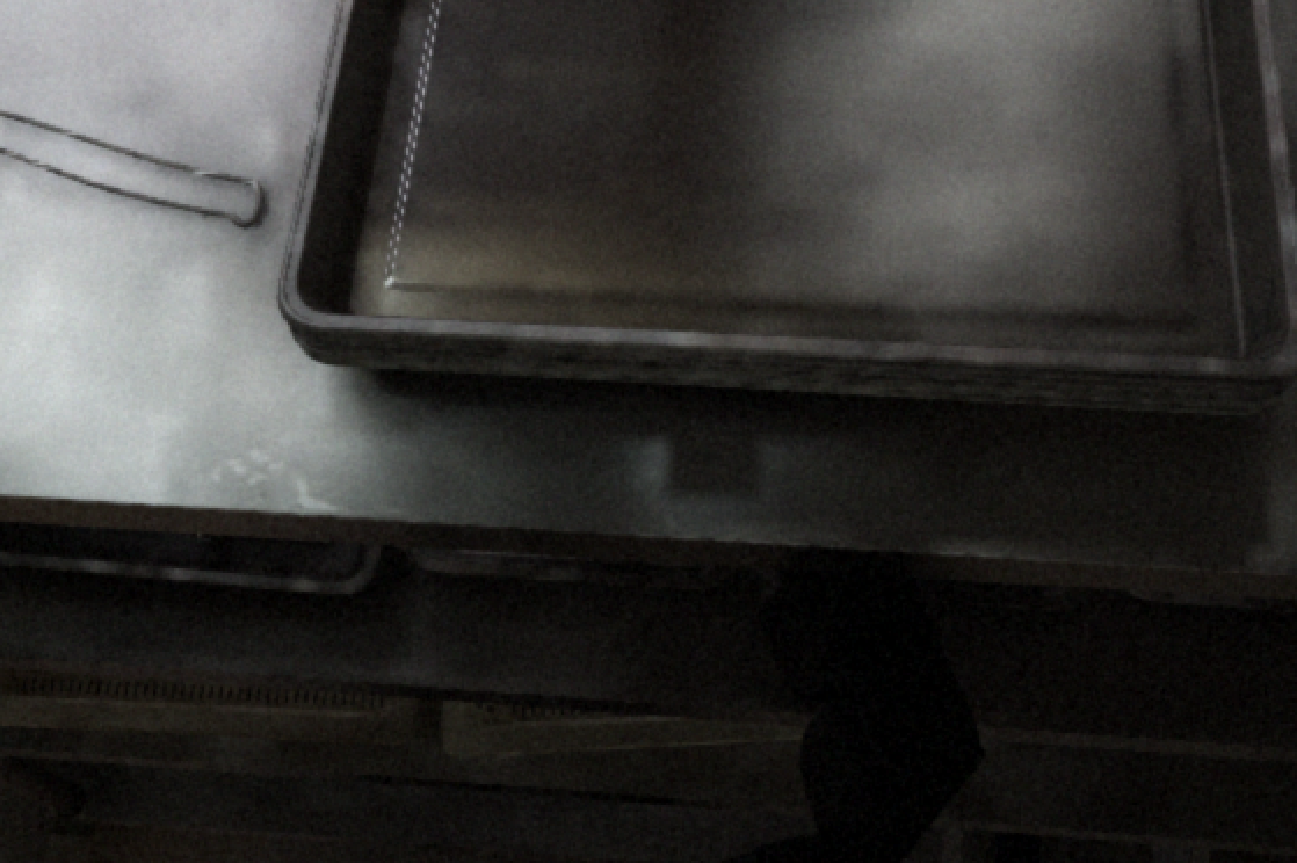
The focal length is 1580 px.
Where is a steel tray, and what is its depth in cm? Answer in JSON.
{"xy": [718, 75], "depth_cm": 104.8}
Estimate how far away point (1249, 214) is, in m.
0.965
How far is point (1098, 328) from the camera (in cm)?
95.4
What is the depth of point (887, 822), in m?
1.036
